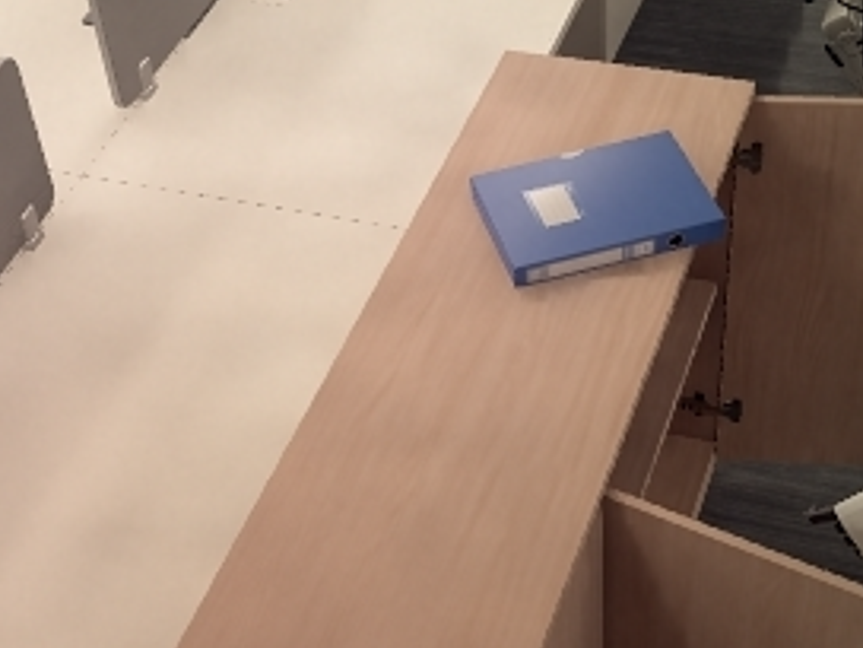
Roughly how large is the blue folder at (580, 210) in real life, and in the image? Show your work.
Real span ≈ 32.8 cm
Endpoints: (488, 233), (703, 181)
Span in the image = √((703 - 488)² + (233 - 181)²) = 221 px
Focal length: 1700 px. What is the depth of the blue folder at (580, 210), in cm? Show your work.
Depth = focal length × real span / span in the image = 1700 × 32.8 / 221 = 252.3 cm
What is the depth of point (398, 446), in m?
2.227
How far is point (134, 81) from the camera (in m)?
3.009
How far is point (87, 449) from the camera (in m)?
2.466
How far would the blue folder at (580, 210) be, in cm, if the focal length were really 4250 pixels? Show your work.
Depth = focal length × real span / span in the image = 4250 × 32.8 / 221 = 630.8 cm
